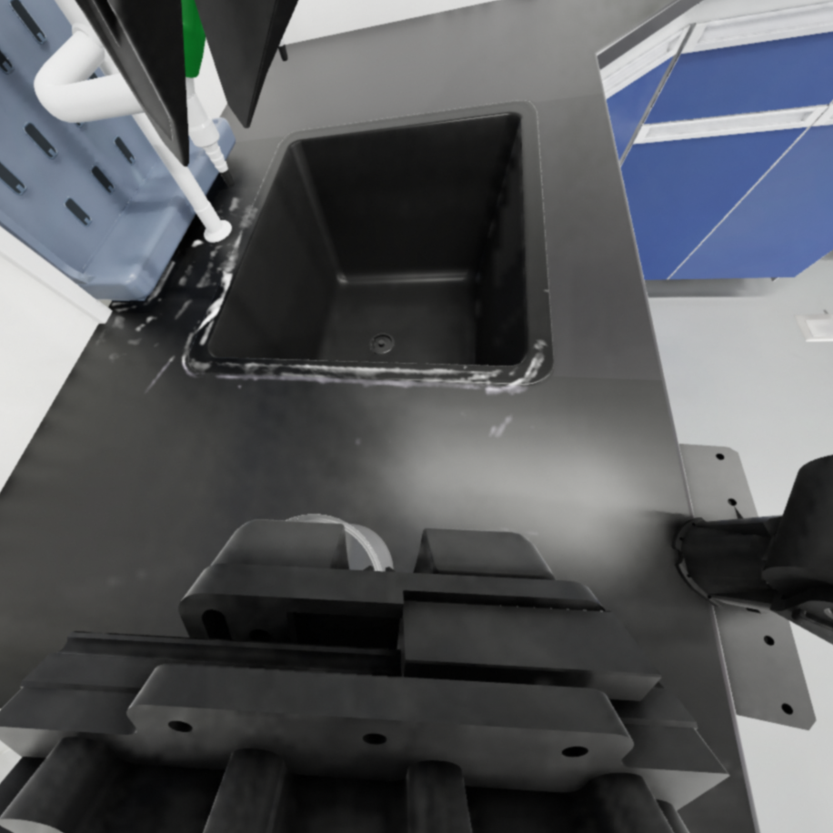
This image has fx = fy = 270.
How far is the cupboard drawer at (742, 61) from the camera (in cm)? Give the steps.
True size ≈ 20.6 cm
Edges: (737, 16), (748, 112)
Size in pixels = √((748 − 737)² + (112 − 16)²) = 97 px
Depth = focal length × true size ÷ size in pixels = 270 × 20.6 ÷ 97 = 57.3 cm
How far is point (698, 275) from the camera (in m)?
1.033
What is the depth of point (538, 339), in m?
0.297
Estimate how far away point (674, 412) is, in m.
0.998
